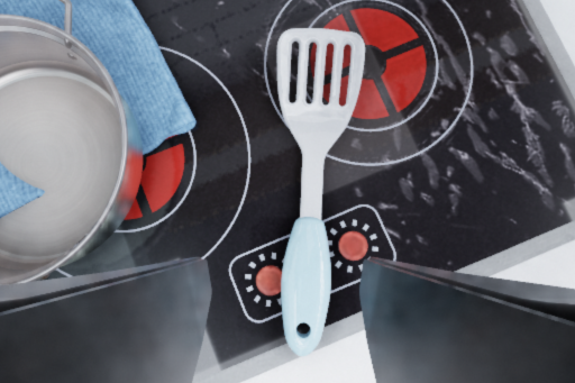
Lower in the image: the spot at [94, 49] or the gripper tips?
The gripper tips
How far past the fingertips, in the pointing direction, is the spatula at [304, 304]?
3.7 centimeters
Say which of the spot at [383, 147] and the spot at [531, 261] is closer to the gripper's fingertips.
The spot at [383, 147]
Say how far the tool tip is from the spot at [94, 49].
14.6 centimeters
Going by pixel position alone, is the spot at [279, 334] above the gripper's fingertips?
No
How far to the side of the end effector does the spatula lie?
Right 0.6 centimeters
